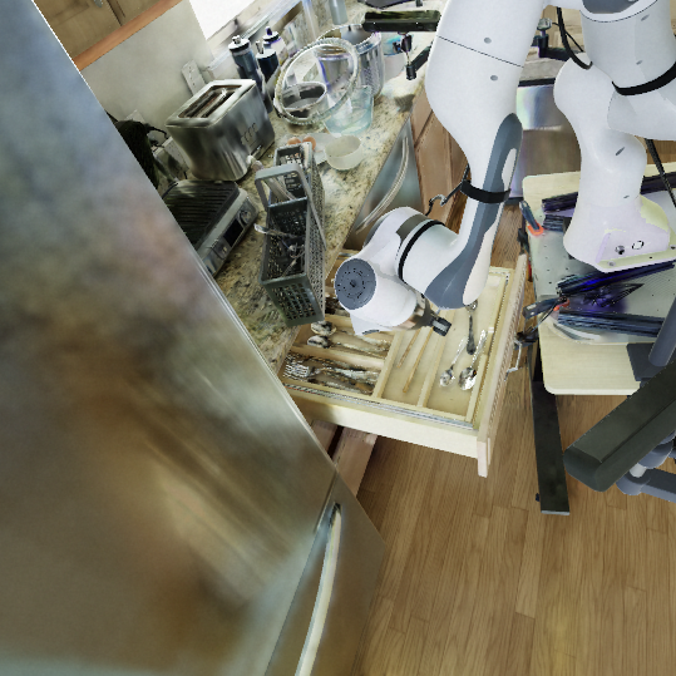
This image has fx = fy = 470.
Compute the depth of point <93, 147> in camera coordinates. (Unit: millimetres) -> 406mm
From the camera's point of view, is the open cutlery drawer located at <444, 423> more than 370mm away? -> Yes
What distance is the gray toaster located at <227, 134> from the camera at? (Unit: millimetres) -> 1304mm
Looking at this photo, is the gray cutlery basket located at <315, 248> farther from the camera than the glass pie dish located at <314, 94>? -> No
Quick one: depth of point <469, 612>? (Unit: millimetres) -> 1397mm
